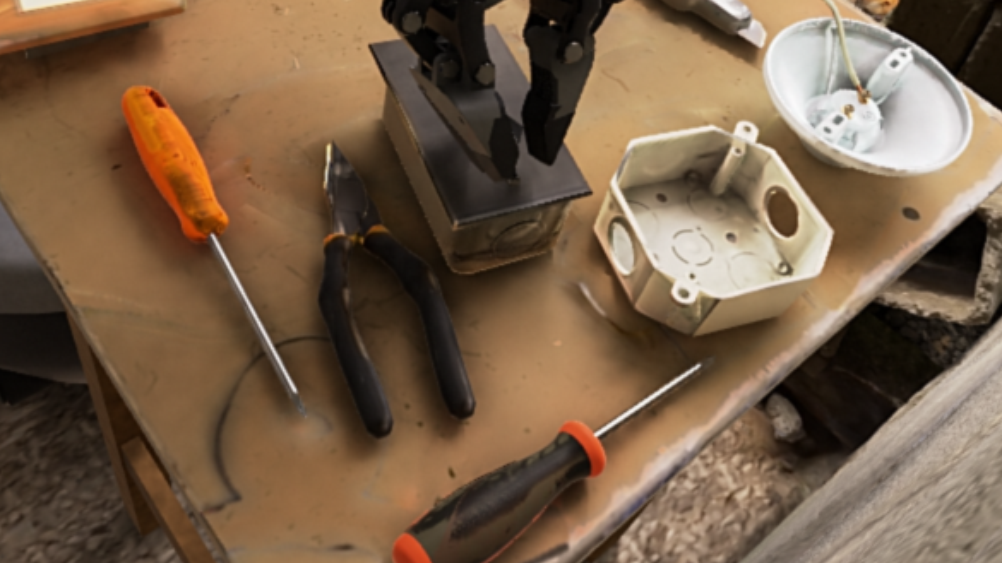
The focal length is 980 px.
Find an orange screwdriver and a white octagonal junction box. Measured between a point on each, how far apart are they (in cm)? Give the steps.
Orange screwdriver: at (165, 154), depth ≈ 43.3 cm
White octagonal junction box: at (682, 211), depth ≈ 47.8 cm
Offset in the image plane ≈ 24.3 cm
Depth offset = 47.8 - 43.3 = 4.5 cm
Total distance = √(offset in the image plane² + depth offset²) = √(24.3² + 4.5²) = 24.7 cm
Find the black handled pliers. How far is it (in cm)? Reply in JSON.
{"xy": [369, 391], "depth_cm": 38.4}
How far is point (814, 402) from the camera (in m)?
1.208
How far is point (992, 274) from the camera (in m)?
0.991
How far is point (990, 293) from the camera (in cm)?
98.8
